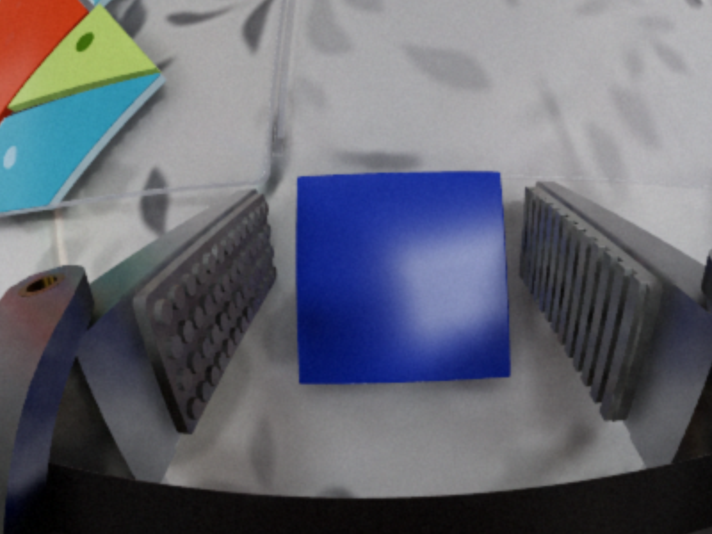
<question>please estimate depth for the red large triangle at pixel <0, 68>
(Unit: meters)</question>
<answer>0.121</answer>
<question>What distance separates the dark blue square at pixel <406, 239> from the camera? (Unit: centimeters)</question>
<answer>10.1</answer>
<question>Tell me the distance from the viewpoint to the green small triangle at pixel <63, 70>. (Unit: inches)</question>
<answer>4.6</answer>
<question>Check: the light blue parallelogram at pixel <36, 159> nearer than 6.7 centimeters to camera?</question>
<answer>No</answer>
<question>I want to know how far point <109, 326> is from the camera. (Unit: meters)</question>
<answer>0.044</answer>
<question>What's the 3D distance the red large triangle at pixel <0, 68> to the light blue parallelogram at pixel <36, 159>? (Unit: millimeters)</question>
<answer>56</answer>
